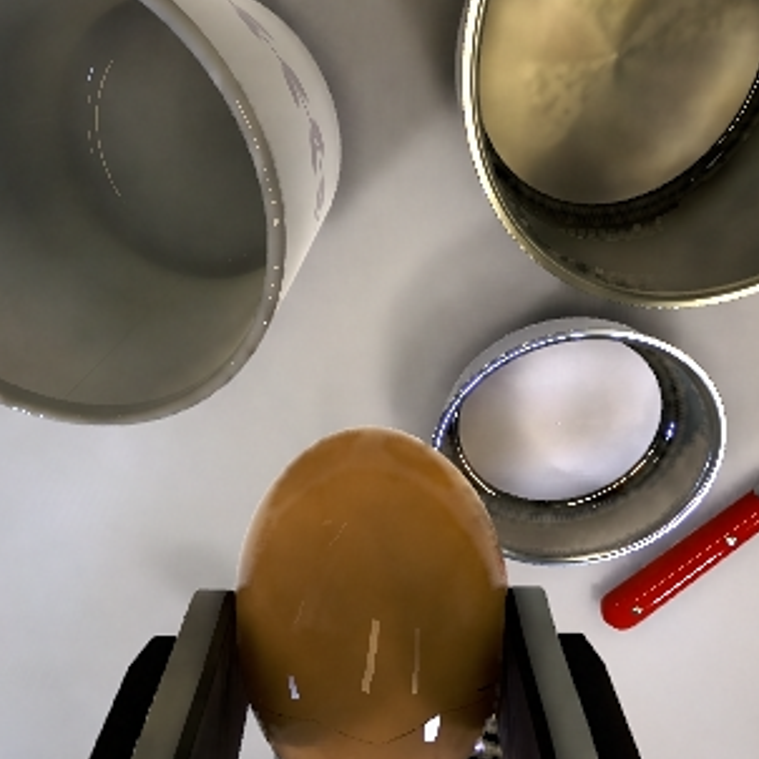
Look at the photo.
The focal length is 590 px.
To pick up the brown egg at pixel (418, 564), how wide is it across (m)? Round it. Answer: About 0.04 m
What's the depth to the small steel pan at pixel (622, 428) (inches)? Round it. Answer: About 9 in
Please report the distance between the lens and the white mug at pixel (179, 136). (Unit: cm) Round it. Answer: About 17 cm
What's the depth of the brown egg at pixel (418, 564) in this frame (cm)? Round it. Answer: About 8 cm
